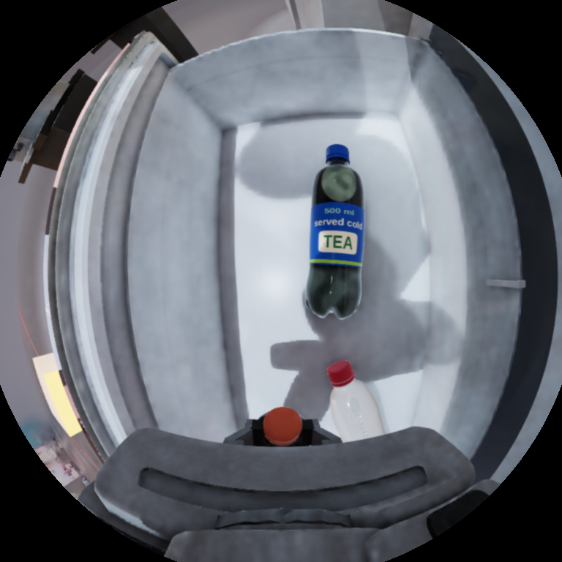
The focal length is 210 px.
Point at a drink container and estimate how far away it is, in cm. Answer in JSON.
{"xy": [338, 274], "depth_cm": 19.8}
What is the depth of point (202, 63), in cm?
14.2
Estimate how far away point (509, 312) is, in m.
0.093
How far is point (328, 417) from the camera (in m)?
0.265
